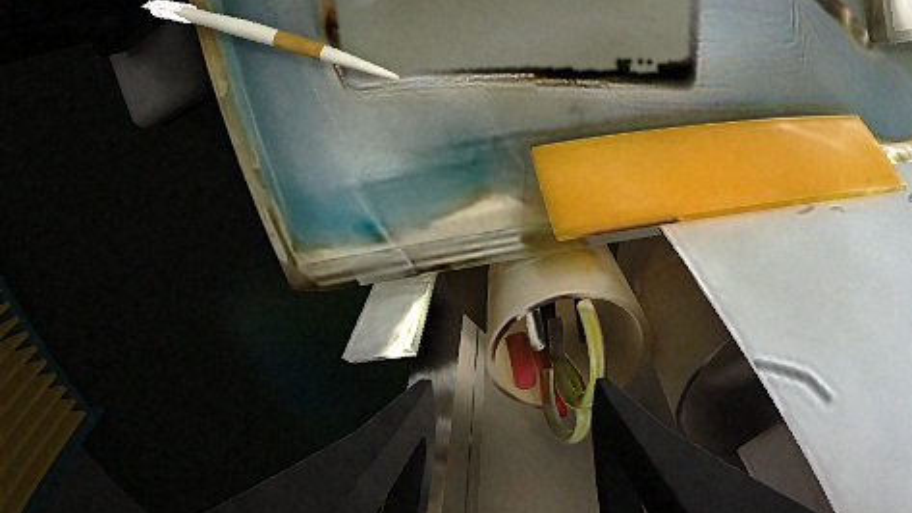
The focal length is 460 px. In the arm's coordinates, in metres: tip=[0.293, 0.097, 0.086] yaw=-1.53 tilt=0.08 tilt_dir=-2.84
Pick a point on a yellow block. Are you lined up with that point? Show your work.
Yellow block: at (729, 184)
Spot straight below the gripper: (508, 202)
Offset right in the picture: about 0.097 m
Offset up in the picture: about 0.023 m
Picture right, in the arm's axes = (cos(yaw), sin(yaw)) = (cos(-1.53), sin(-1.53)) = (0.041, -0.999)
Picture up, in the arm's axes = (-sin(yaw), cos(yaw)) = (0.999, 0.041)
Move = offset right * picture right + offset up * picture up = 0.097 * (0.041, -0.999) + 0.023 * (0.999, 0.041) = (0.027, -0.096) m
Goal = tip + move = (0.293, 0.097) + (0.027, -0.096) = (0.320, 0.001) m
Distance to move = sqrt(0.027^2 + (-0.096)^2) = 0.100 m
Lined up (within 0.02 m)? 0.100 >= 0.02, so no
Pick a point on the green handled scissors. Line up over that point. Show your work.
Green handled scissors: at (577, 396)
Spot straight below the gripper: (508, 202)
Offset right in the picture: about 0.030 m
Offset up in the picture: about -0.068 m
Picture right, in the arm's axes = (cos(yaw), sin(yaw)) = (cos(-1.53), sin(-1.53)) = (0.041, -0.999)
Picture up, in the arm's axes = (-sin(yaw), cos(yaw)) = (0.999, 0.041)
Move = offset right * picture right + offset up * picture up = 0.030 * (0.041, -0.999) + (-0.068) * (0.999, 0.041) = (-0.067, -0.033) m
Goal = tip + move = (0.293, 0.097) + (-0.067, -0.033) = (0.226, 0.064) m
Distance to move = sqrt((-0.067)^2 + (-0.033)^2) = 0.075 m
Lined up before the move (within 0.02 m)? 0.075 >= 0.02, so no
